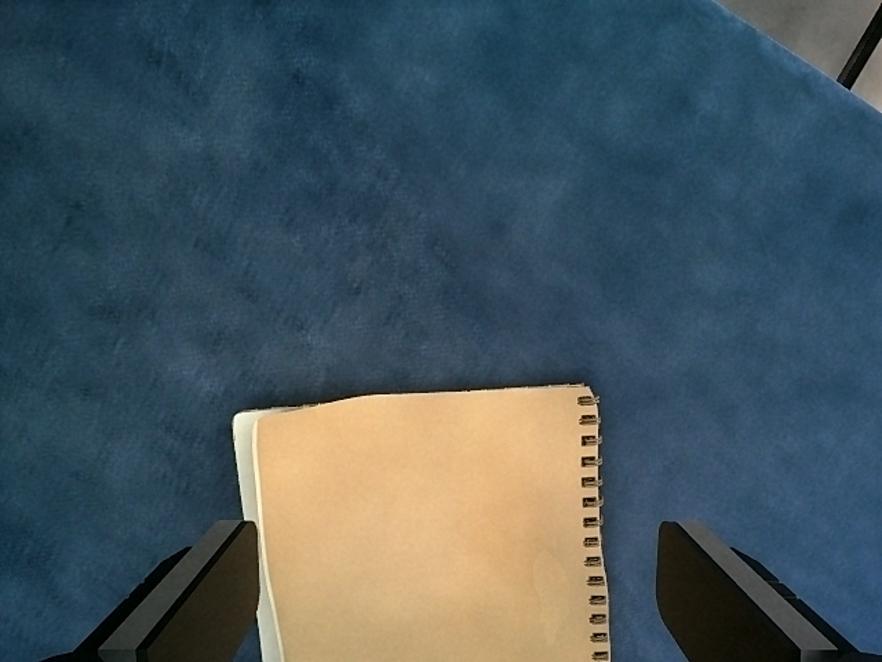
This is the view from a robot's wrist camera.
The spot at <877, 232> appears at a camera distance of 19.3 cm.
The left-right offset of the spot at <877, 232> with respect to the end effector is 17.4 cm to the right.
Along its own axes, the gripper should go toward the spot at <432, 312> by 0.7 cm to the left and 4.6 cm up.
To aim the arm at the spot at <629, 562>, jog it 7.9 cm to the right and 6.3 cm down.
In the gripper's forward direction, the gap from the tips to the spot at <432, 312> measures 9.5 cm.
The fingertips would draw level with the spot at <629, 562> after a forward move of 9.4 cm.
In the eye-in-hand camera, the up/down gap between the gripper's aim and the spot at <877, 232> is 7.9 cm up.
